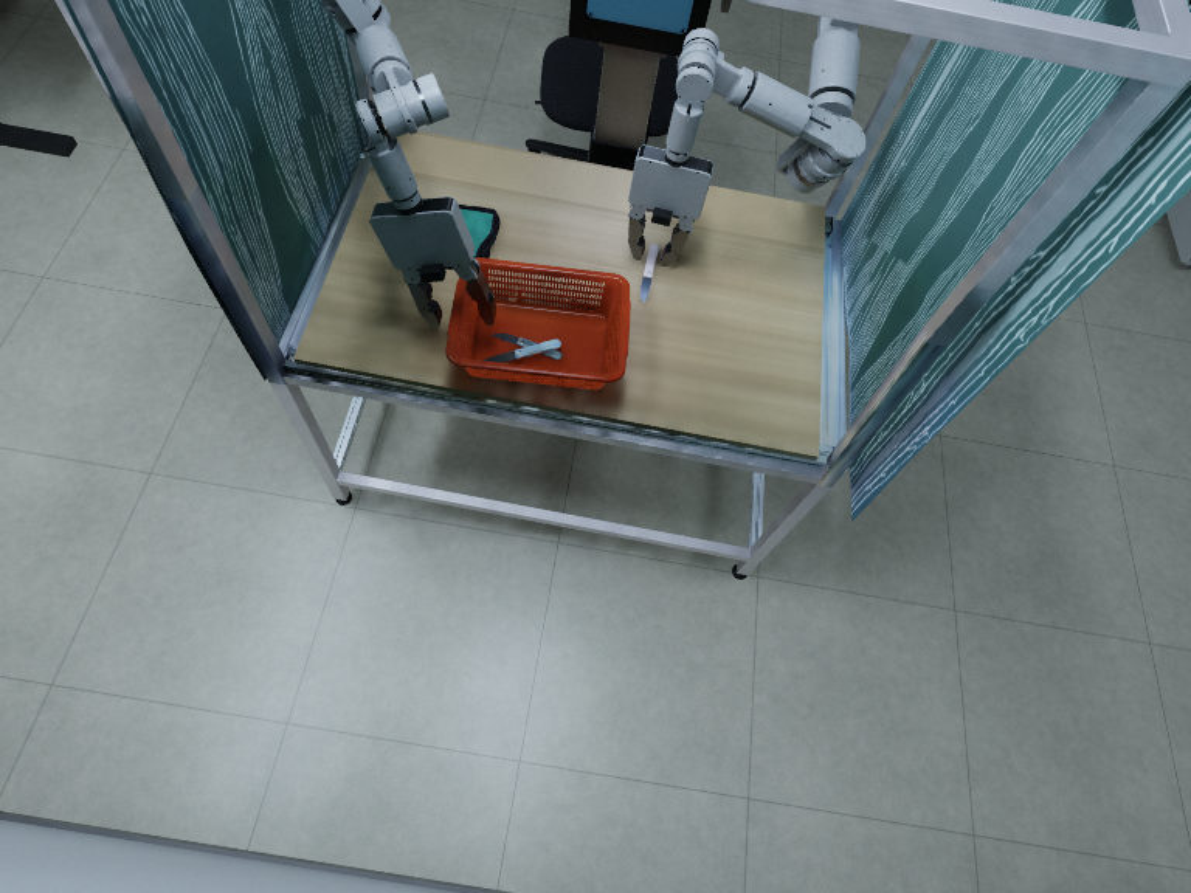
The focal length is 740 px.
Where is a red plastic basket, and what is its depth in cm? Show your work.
Position in the image: (596, 334)
Opposite edges: (451, 314), (629, 334)
Apparent size = sqrt((629 - 451)^2 + (334 - 314)^2) = 179 px
Actual size: about 35.7 cm
Distance from the camera = focal length * actual size / apparent size = 740 * 35.7 / 179 = 147.6 cm
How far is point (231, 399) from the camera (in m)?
2.281
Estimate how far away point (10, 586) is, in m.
1.970
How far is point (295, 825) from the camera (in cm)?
179.0
